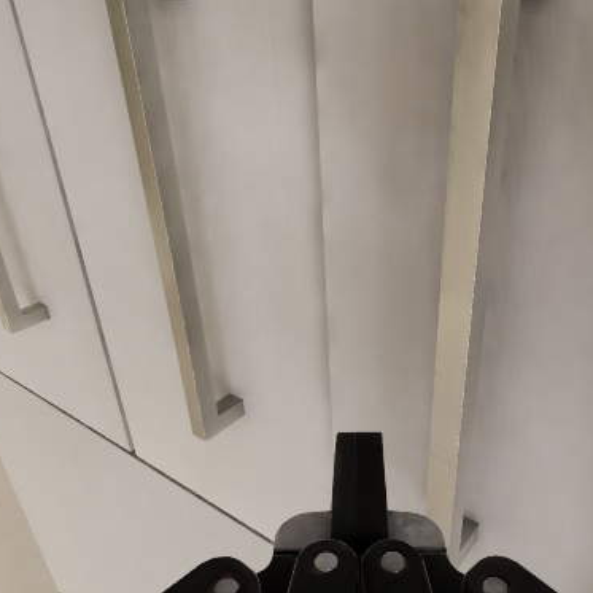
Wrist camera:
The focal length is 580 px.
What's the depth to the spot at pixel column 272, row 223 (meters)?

0.282 m

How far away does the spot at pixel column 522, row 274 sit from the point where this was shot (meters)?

0.198 m

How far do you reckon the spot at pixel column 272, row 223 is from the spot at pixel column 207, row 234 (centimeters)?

5.1 cm

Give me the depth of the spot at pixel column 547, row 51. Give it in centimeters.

16.9 cm

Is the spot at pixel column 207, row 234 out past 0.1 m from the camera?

yes

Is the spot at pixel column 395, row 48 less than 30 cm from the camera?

yes

